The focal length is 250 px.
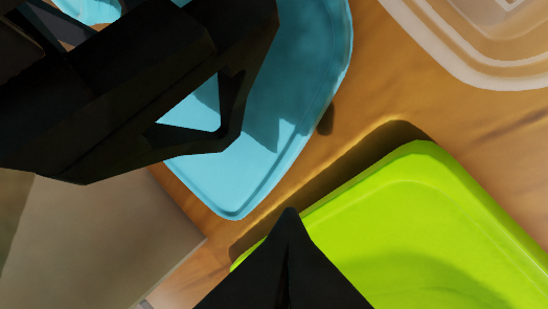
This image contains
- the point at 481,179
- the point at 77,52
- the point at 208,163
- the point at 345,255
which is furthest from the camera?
the point at 208,163

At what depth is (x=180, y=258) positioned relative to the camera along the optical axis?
249mm

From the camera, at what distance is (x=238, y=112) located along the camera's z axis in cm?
11.2

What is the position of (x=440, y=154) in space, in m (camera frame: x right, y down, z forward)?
(0.066, 0.000, 0.089)

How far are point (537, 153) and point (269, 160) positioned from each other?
0.393ft

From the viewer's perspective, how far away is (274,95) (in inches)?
4.99

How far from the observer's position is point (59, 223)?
0.224 m

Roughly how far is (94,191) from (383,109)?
257mm

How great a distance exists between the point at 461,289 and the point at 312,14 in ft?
0.455

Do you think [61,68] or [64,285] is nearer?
[61,68]

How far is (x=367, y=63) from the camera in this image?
0.097 m

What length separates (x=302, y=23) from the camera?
0.101 metres

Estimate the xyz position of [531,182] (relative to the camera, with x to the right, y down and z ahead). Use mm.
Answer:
(94, 10, 79)

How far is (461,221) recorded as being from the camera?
0.303ft

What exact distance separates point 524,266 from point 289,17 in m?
0.133

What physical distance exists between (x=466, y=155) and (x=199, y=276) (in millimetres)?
341

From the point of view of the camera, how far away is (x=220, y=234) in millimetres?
248

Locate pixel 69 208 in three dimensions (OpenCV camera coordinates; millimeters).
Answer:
(-167, 45, 231)

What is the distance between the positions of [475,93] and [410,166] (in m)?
0.034

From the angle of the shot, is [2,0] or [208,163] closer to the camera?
[2,0]

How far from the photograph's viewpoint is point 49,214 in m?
0.224

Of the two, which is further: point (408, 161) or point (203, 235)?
point (203, 235)

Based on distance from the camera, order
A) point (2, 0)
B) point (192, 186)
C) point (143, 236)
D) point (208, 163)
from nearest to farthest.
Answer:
point (2, 0) < point (208, 163) < point (192, 186) < point (143, 236)
